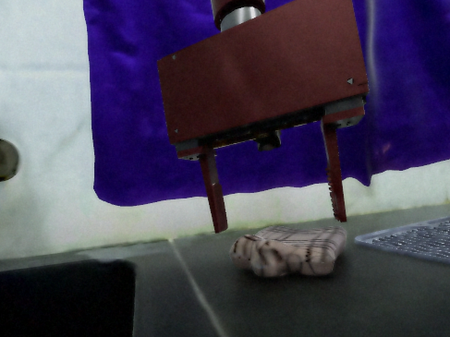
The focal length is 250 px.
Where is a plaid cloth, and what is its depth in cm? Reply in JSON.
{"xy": [311, 257], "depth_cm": 23.3}
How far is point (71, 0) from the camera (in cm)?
42.6
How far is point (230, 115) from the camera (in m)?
0.210
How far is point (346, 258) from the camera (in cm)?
27.7
